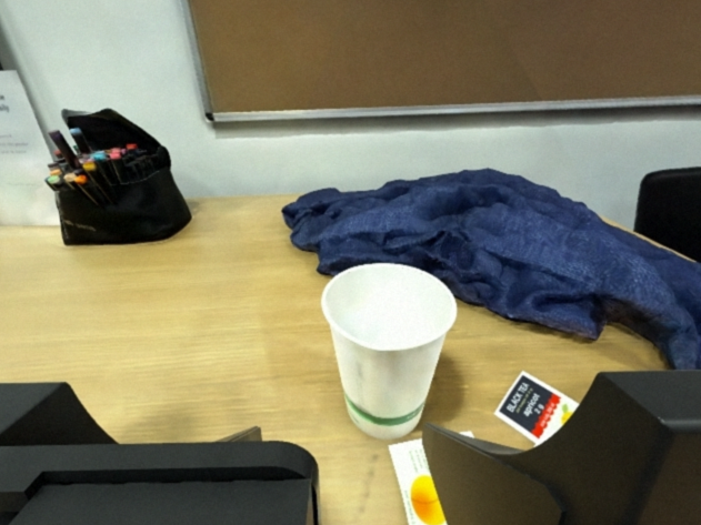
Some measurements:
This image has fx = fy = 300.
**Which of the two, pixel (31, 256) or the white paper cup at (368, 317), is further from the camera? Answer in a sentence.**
Of the pair pixel (31, 256) and the white paper cup at (368, 317), the one farther out is pixel (31, 256).

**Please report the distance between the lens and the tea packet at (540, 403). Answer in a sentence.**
Measured from the camera, the tea packet at (540, 403) is 0.254 m away.

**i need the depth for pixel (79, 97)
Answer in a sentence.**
Pixel (79, 97) is at a depth of 0.656 m.

